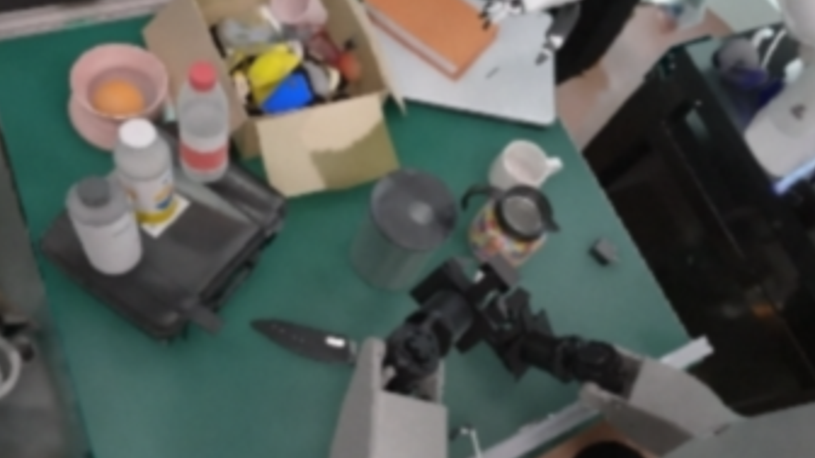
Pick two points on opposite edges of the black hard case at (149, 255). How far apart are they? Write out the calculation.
Physical size ≈ 21.4 cm
Edges: (111, 310), (203, 181)
Apparent size = √((203 - 111)² + (310 - 181)²) = 158 px
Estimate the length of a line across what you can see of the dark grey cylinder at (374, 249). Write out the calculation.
Physical size ≈ 12.6 cm
Edges: (351, 237), (419, 273)
Apparent size = √((419 - 351)² + (273 - 237)²) = 77 px
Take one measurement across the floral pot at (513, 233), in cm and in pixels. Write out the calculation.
Physical size ≈ 14.4 cm
Edges: (471, 225), (557, 225)
Apparent size = 557 - 471 = 86 px
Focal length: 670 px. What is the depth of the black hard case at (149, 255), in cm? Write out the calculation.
Distance from the camera = focal length × physical size / apparent size = 670 × 21.4 / 158 = 90.7 cm
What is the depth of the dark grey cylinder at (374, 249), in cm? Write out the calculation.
Distance from the camera = focal length × physical size / apparent size = 670 × 12.6 / 77 = 109.6 cm
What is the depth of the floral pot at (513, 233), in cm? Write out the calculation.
Distance from the camera = focal length × physical size / apparent size = 670 × 14.4 / 86 = 112.2 cm
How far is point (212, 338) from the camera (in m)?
0.993
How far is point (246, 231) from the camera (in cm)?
94.2
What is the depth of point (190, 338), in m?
0.985
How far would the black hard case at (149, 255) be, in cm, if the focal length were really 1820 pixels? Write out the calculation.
Distance from the camera = focal length × physical size / apparent size = 1820 × 21.4 / 158 = 246.5 cm
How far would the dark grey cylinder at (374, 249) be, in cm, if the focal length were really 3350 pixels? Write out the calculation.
Distance from the camera = focal length × physical size / apparent size = 3350 × 12.6 / 77 = 548.2 cm
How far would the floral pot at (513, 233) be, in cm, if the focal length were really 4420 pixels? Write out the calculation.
Distance from the camera = focal length × physical size / apparent size = 4420 × 14.4 / 86 = 740.1 cm
